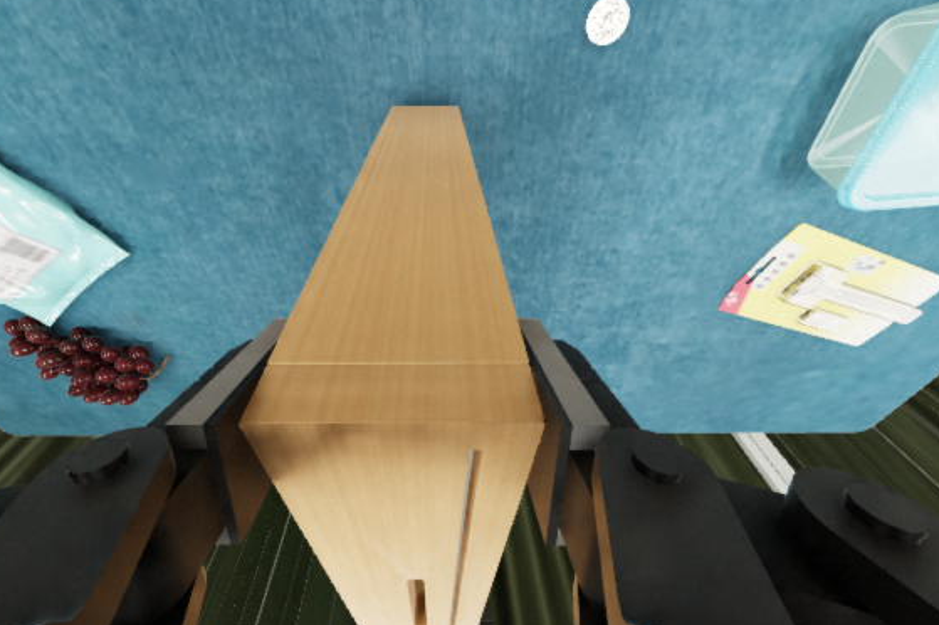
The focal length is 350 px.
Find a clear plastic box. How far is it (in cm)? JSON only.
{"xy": [901, 37], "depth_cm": 20.7}
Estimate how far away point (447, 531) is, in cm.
7.7
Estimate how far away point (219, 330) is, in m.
0.379
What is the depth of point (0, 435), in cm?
58.9
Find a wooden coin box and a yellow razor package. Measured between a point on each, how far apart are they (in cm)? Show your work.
Wooden coin box: at (393, 419), depth ≈ 5.2 cm
Yellow razor package: at (823, 269), depth ≈ 31.5 cm
Offset across the image ≈ 35.7 cm
Depth offset = 31.5 - 5.2 = 26.3 cm
Straight-line distance = √(offset across the image² + depth offset²) = √(35.7² + 26.3²) = 44.3 cm
